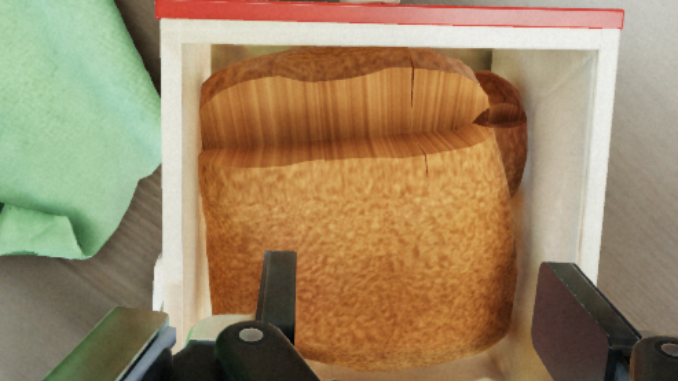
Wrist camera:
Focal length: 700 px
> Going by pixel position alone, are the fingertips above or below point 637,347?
above
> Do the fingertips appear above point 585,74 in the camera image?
no
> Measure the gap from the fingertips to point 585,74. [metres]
0.071
